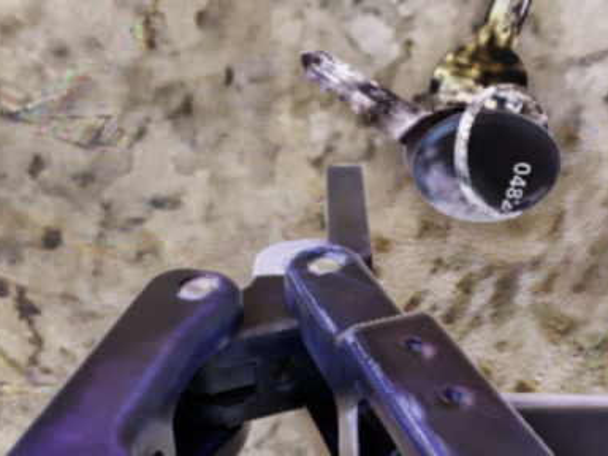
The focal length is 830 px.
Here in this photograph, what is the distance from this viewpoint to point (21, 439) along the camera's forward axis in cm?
8.9

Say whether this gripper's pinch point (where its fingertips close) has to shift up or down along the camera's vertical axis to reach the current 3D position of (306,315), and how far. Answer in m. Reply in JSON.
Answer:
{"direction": "down", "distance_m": 0.018}

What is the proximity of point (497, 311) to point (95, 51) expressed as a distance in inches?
4.54

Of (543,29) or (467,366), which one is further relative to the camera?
(543,29)

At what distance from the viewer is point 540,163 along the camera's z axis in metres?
0.18

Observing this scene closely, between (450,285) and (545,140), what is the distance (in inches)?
1.84

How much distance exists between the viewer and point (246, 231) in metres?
0.19

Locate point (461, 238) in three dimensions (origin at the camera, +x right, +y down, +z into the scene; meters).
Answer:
(0.038, 0.002, 0.198)

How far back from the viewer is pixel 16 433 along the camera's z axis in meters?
0.21

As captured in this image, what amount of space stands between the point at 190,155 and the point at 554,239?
90 mm

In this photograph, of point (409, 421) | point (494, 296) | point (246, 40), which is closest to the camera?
point (409, 421)

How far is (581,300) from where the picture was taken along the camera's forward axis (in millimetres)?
211

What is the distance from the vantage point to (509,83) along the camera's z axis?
0.587 ft

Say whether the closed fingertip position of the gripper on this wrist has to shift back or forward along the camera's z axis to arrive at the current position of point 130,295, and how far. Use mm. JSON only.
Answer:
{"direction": "forward", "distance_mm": 29}

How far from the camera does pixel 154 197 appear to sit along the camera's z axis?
0.18 meters

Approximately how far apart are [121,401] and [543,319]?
14.4cm

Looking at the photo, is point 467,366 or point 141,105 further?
point 141,105

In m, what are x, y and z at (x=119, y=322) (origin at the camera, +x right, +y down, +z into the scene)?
(-0.024, 0.012, 0.108)

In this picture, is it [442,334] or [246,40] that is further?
[246,40]

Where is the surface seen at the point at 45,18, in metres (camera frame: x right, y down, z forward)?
(-0.051, -0.042, 0.165)

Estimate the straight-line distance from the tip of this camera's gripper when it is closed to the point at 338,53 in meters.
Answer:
0.04

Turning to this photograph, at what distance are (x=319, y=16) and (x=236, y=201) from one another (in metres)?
0.04

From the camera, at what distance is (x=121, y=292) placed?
196 millimetres

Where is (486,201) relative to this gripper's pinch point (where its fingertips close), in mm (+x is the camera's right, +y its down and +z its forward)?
(3, 0, 15)

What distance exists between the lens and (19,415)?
210 mm

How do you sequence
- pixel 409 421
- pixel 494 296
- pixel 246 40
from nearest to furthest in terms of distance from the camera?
pixel 409 421 < pixel 246 40 < pixel 494 296
